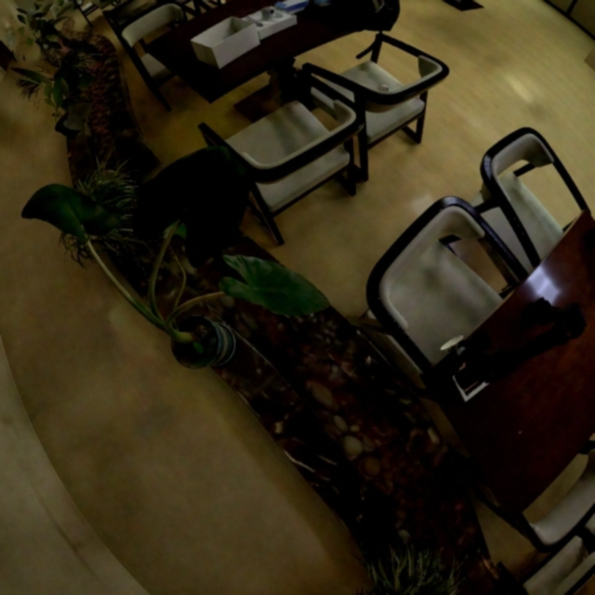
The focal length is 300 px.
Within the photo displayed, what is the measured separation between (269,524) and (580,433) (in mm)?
1770

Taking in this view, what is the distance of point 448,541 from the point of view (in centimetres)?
134.3

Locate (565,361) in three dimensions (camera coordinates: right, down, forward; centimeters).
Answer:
(106.9, 25.4, 85.1)

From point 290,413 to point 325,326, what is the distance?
47.5cm

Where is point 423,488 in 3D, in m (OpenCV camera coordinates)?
(0.740, 1.122, 1.424)

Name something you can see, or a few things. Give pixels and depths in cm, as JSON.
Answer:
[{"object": "potted plant", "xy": [191, 215], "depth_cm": 72.5}, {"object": "white box", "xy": [222, 35], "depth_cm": 123.2}, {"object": "grassy plant", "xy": [403, 576], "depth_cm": 97.5}, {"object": "spider plant", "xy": [100, 194], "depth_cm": 140.5}]

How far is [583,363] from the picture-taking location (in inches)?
32.95

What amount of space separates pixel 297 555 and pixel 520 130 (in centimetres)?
276.2

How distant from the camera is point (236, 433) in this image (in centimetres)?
163.6

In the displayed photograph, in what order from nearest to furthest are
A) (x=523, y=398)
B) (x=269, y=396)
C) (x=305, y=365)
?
1. (x=523, y=398)
2. (x=269, y=396)
3. (x=305, y=365)

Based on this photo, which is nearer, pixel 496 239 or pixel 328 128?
pixel 496 239

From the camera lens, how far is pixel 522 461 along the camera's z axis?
0.807m

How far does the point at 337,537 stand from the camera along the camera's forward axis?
1.463 meters

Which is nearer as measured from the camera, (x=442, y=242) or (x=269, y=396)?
(x=442, y=242)

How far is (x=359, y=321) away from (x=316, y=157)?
0.750m

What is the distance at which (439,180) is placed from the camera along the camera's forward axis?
5.969 feet

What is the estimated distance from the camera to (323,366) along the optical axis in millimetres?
1578

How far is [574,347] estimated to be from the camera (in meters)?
0.855
